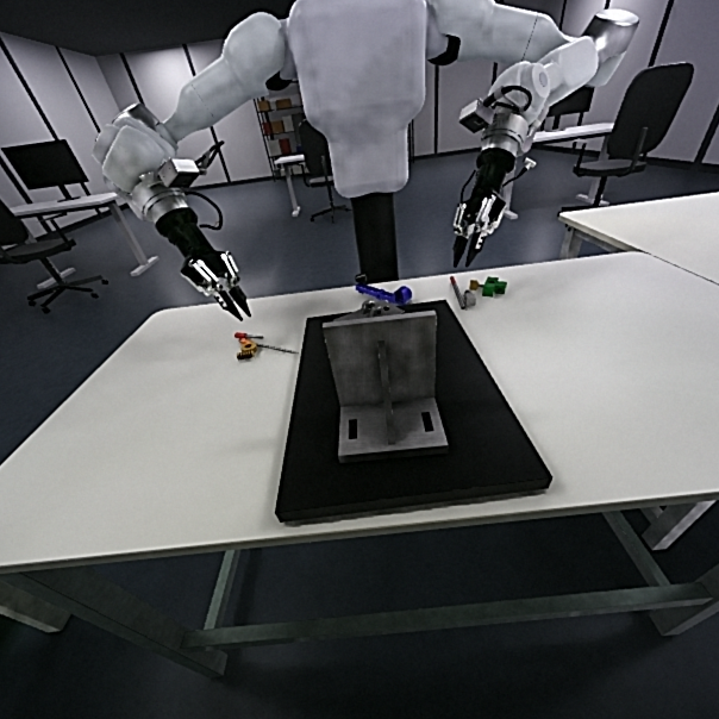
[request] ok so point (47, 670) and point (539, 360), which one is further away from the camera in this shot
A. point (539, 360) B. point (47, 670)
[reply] B. point (47, 670)
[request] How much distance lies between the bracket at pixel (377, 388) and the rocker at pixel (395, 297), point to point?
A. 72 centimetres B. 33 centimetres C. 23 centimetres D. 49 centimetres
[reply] B. 33 centimetres
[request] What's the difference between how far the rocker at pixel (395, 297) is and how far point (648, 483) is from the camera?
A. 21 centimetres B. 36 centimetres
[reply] B. 36 centimetres
